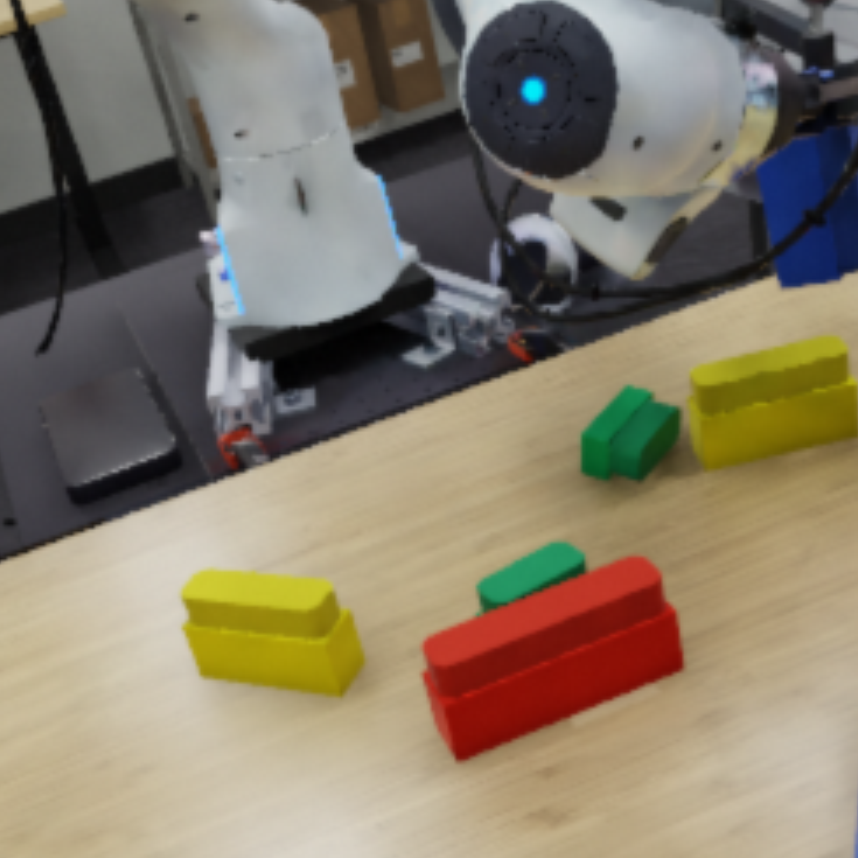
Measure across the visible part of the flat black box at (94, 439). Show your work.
Real size ≈ 9.4 cm
Edges: (56, 454), (160, 415)
Size in the image = √((160 - 56)² + (454 - 415)²) = 111 px
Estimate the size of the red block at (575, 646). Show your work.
Real size ≈ 13.0 cm
Edges: (431, 704), (671, 608)
Size in the image = √((671 - 431)² + (704 - 608)²) = 258 px
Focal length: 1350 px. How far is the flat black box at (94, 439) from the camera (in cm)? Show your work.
Depth = focal length · real size / size in the image = 1350 · 9.4 / 111 = 114.3 cm
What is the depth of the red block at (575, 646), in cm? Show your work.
Depth = focal length · real size / size in the image = 1350 · 13.0 / 258 = 68.0 cm
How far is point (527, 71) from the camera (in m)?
0.556
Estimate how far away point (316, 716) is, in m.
0.729
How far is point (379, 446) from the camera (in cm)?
96.3
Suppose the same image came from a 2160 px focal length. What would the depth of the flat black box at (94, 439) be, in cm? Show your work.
Depth = focal length · real size / size in the image = 2160 · 9.4 / 111 = 182.9 cm
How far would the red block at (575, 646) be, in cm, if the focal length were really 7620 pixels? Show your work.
Depth = focal length · real size / size in the image = 7620 · 13.0 / 258 = 384.0 cm
